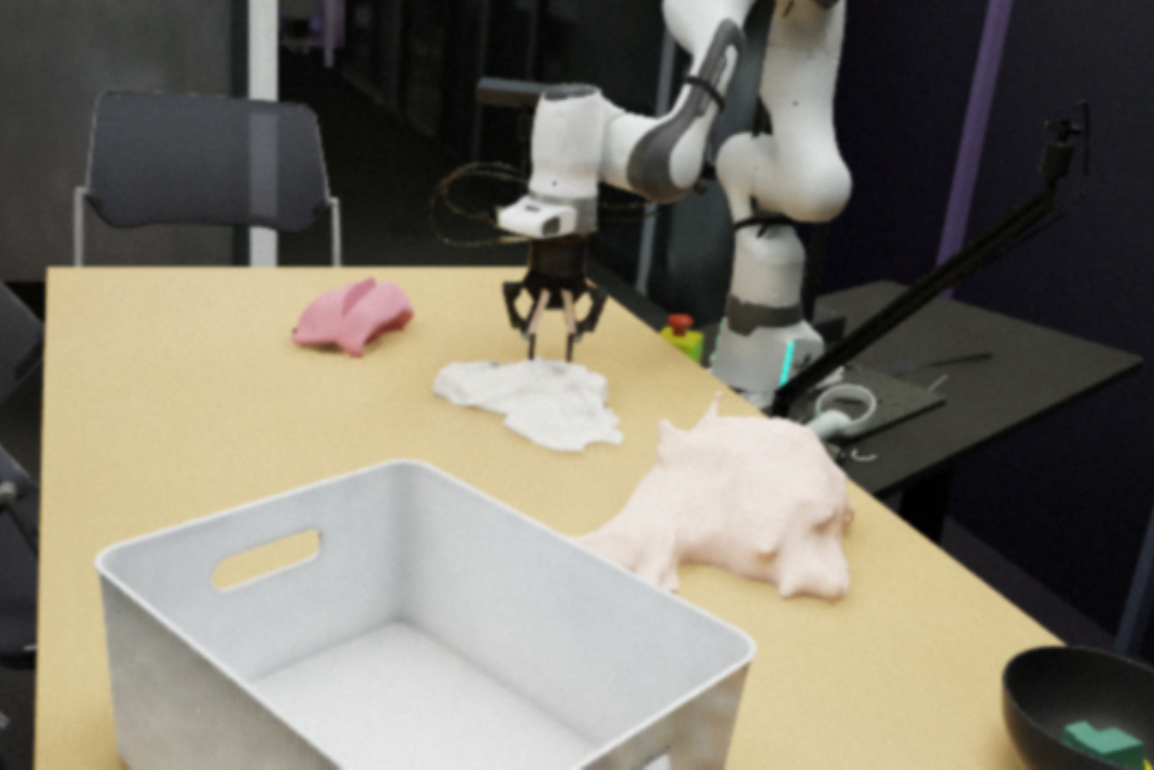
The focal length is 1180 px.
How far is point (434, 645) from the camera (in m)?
1.03
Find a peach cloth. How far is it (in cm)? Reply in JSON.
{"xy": [762, 530], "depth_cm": 120.9}
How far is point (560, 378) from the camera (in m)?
1.59
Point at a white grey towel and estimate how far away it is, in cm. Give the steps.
Pixel: (543, 395)
Endpoints: (450, 364), (620, 428)
Size in the image = √((620 - 450)² + (428 - 364)²) = 182 px
Actual size ≈ 24.8 cm
Distance from the camera = focal length × actual size / size in the image = 1180 × 24.8 / 182 = 160.8 cm
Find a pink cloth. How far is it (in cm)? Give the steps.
Pixel: (358, 317)
Endpoints: (331, 291), (367, 344)
Size in the image = √((367 - 331)² + (344 - 291)²) = 64 px
Actual size ≈ 9.7 cm
Distance from the camera = focal length × actual size / size in the image = 1180 × 9.7 / 64 = 178.8 cm
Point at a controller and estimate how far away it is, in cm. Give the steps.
Pixel: (825, 430)
Endpoints: (813, 418), (876, 401)
Size in the image = √((876 - 813)² + (418 - 401)²) = 65 px
Actual size ≈ 10.2 cm
Distance from the camera = focal length × actual size / size in the image = 1180 × 10.2 / 65 = 185.2 cm
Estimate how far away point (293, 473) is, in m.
1.32
